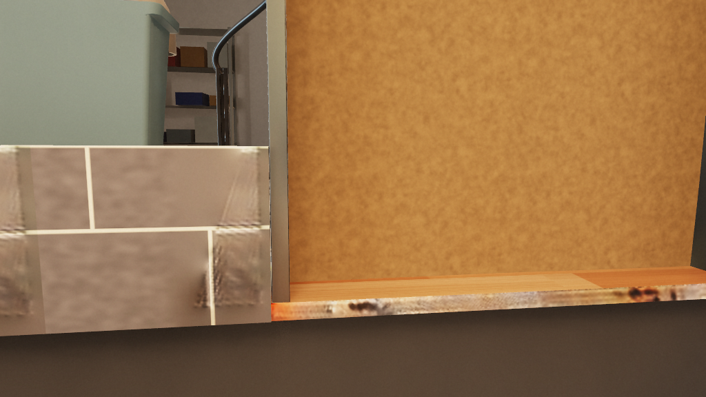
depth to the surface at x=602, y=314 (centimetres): 33
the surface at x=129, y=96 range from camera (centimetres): 27
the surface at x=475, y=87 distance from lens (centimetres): 33
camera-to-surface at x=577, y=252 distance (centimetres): 36
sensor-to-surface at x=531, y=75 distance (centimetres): 33
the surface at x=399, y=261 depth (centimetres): 34
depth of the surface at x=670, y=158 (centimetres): 36
